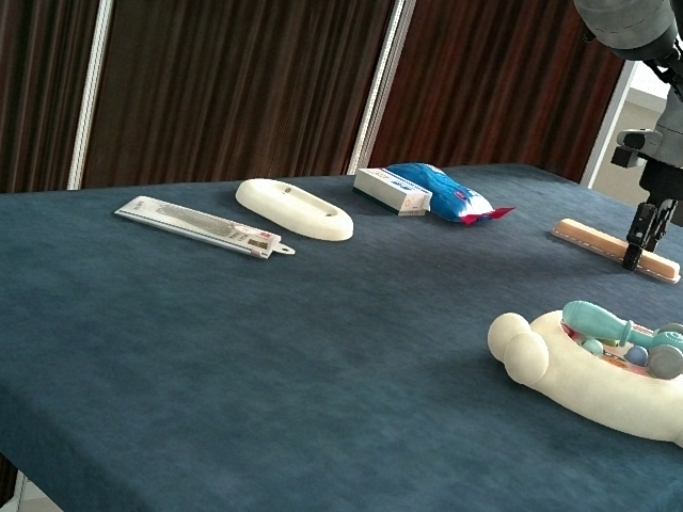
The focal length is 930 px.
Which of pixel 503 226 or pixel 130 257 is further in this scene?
pixel 503 226

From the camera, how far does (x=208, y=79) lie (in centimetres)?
135.5

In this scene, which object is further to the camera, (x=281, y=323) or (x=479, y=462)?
(x=281, y=323)

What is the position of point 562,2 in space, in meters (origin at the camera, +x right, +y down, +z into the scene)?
(0.440, -0.504, 1.848)

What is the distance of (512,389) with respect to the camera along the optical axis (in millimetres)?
886

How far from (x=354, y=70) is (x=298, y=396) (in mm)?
867

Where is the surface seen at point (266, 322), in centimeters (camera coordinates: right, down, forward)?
(-7.1, 6.3, 87.9)

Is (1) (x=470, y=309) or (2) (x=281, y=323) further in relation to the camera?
(1) (x=470, y=309)

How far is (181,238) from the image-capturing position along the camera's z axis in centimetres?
102.3

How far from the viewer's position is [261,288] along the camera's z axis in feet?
3.125

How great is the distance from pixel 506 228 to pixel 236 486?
2.880 feet

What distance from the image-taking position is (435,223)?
1.343 m

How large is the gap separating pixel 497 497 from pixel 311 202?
594 millimetres

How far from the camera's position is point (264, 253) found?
1.031 meters

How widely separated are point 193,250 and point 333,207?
25.8cm

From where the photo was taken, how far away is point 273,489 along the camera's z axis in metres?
0.635

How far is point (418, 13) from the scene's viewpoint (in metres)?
2.001
